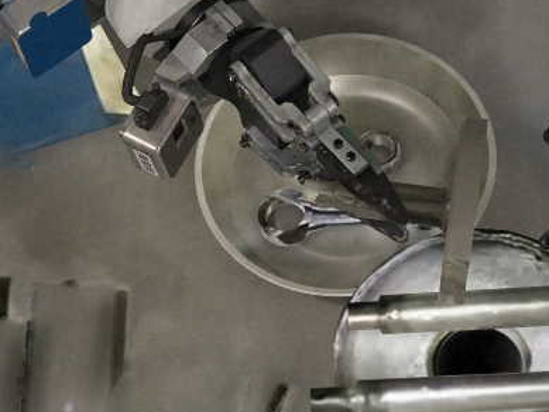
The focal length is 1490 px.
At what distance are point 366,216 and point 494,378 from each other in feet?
0.407

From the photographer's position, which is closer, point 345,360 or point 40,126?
point 345,360

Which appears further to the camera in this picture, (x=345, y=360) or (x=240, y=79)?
(x=345, y=360)

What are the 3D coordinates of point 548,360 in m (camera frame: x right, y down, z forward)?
(0.155, 0.088, 0.859)

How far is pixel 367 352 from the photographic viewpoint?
34.41 inches

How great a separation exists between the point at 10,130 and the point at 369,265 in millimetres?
310

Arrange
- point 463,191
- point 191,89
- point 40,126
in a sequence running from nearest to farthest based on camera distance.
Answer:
point 463,191
point 191,89
point 40,126

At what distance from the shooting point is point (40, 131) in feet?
3.951

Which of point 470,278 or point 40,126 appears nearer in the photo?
point 470,278

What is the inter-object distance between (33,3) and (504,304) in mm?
315

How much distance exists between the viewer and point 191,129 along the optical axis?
2.701 ft

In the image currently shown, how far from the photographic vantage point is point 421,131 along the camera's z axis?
46.40 inches

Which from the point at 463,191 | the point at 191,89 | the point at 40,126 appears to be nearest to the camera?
the point at 463,191

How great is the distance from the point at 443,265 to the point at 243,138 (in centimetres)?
16.2

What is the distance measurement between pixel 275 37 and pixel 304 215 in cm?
38.3

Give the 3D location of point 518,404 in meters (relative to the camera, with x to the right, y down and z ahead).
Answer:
(0.134, 0.109, 0.828)

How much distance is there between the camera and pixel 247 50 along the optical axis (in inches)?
30.86

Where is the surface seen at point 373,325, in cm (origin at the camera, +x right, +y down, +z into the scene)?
(5.7, 6.9, 86.6)

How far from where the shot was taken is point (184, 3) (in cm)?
81.7

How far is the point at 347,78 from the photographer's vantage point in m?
1.198

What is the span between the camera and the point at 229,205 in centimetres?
115.6

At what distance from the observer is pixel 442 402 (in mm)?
831
